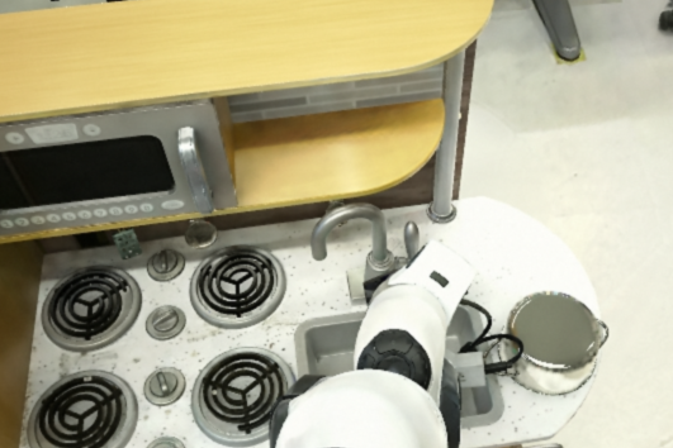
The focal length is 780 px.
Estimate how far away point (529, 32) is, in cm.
228.4
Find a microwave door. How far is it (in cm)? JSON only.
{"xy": [128, 149], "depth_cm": 79.5}
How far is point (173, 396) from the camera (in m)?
1.000
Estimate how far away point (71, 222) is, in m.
0.858
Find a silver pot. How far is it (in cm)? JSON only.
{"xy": [548, 353], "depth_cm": 96.5}
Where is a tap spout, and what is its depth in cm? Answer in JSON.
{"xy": [328, 219], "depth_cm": 93.8}
